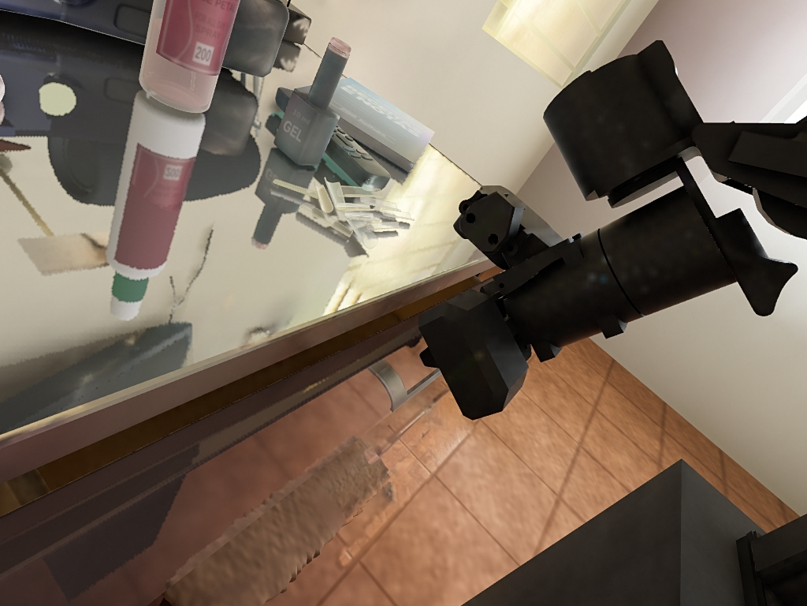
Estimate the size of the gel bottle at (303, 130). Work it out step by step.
True span ≈ 4.5 cm
Opposite edges: (291, 160), (315, 105)
Span in the image = sqrt((315 - 291)^2 + (160 - 105)^2) = 60 px
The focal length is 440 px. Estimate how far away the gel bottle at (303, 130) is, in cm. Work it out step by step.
Distance from the camera = focal length * true span / span in the image = 440 * 4.5 / 60 = 33.0 cm
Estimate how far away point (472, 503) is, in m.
1.29
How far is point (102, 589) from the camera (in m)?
0.19
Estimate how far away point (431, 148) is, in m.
0.62
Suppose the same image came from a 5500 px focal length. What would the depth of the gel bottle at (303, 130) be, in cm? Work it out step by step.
Distance from the camera = focal length * true span / span in the image = 5500 * 4.5 / 60 = 412.5 cm
